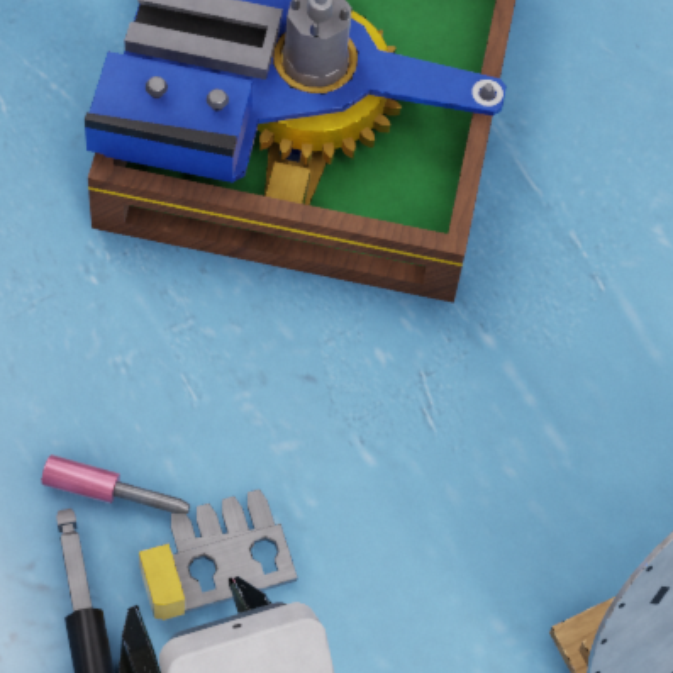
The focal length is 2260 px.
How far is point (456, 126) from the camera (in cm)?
94.4
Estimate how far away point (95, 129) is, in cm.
86.4
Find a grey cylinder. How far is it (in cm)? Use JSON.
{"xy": [309, 39], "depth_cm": 88.0}
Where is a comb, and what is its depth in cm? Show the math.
Position in the image: (166, 573)
Edge pixels: (141, 574), (282, 533)
Apparent size = sqrt((282 - 141)^2 + (574 - 533)^2) = 147 px
True size: about 5.7 cm
Depth = focal length * true size / apparent size = 2260 * 5.7 / 147 = 87.6 cm
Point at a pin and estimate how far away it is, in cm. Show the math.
Position in the image: (82, 482)
Edge pixels: (44, 468), (189, 509)
Apparent size = sqrt((189 - 44)^2 + (509 - 468)^2) = 151 px
True size: about 5.7 cm
Depth = focal length * true size / apparent size = 2260 * 5.7 / 151 = 85.3 cm
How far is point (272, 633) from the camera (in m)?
0.670
